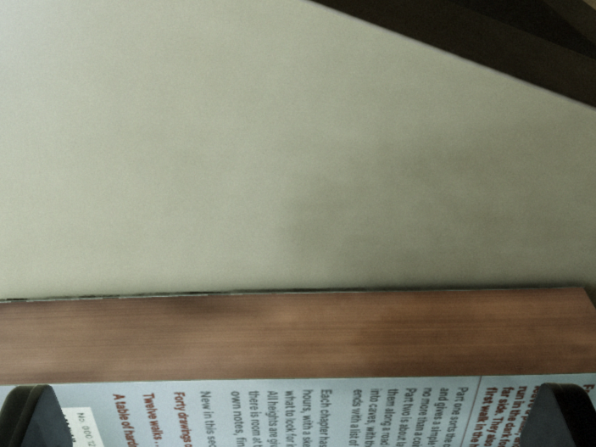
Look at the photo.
Q: Depth ordering question: pixel (x=90, y=365) in front of pixel (x=125, y=21) relative to the camera?
(A) No
(B) Yes
A: A
Q: Is pixel (x=428, y=194) more distant from the camera than 0.1 m?
(A) No
(B) Yes
A: B
Q: please estimate depth for pixel (x=587, y=69)
(A) 0.104 m
(B) 0.165 m
(C) 0.066 m
A: B
Q: Tell me the distance between the camera and pixel (x=591, y=176).
(A) 0.147 m
(B) 0.266 m
A: A
